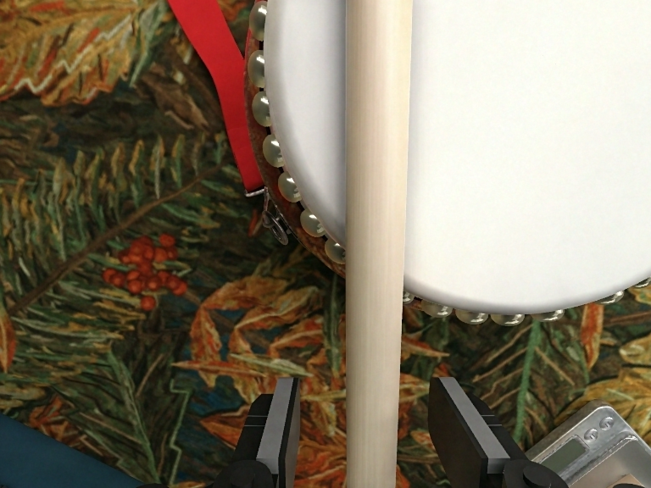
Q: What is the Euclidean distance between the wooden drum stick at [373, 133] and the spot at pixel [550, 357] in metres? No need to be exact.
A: 0.23 m
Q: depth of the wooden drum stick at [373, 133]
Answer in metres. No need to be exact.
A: 0.08 m
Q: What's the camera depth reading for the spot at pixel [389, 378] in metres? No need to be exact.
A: 0.10 m
